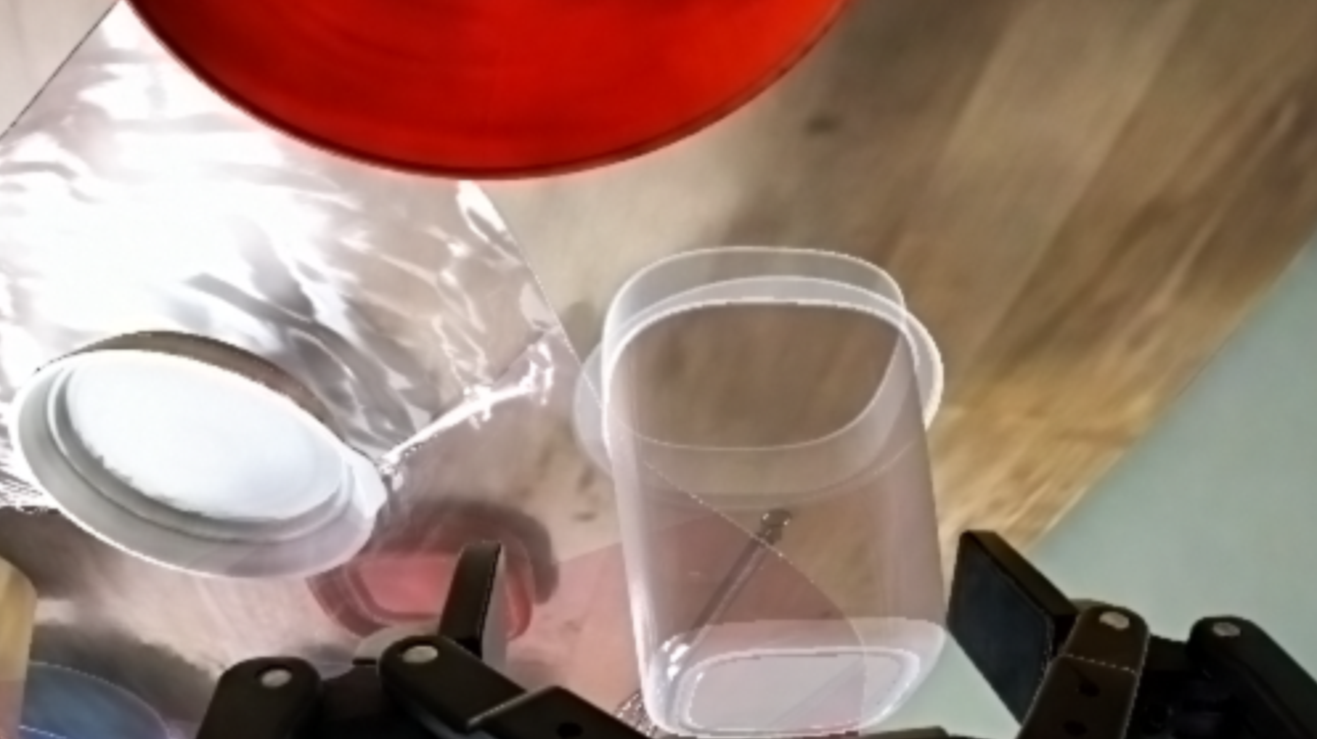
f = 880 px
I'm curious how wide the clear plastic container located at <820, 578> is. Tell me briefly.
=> The clear plastic container located at <820, 578>: about 5.7 cm.
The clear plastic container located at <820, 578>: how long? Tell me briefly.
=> 9.2 cm or so.
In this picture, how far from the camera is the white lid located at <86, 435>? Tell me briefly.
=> 20.2 cm.
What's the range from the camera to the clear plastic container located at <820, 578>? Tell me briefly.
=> About 12.9 cm from the camera.
